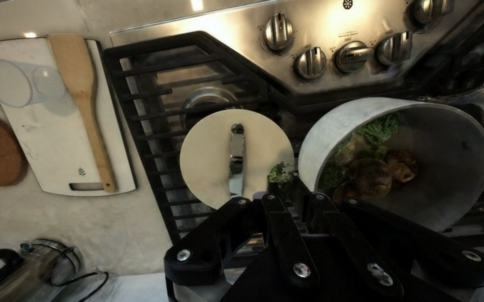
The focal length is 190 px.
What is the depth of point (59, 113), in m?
0.36
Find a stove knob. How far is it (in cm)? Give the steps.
Position in the image: (351, 57)
Endpoints: (344, 44), (363, 65)
Span in the image = sqrt((363 - 344)^2 + (65 - 44)^2) = 28 px
Physical span: about 4.2 cm
Depth = focal length * physical span / span in the image = 190 * 4.2 / 28 = 28.5 cm
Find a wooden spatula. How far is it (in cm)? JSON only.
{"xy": [66, 60], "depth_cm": 31.8}
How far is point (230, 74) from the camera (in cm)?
35.1
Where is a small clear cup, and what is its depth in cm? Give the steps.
Position in the image: (21, 85)
Endpoints: (32, 63), (32, 104)
Span in the image = 104 - 63 = 41 px
Physical span: about 6.4 cm
Depth = focal length * physical span / span in the image = 190 * 6.4 / 41 = 29.7 cm
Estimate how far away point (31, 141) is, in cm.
38.0
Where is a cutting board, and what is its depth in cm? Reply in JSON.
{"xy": [51, 140], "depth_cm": 37.8}
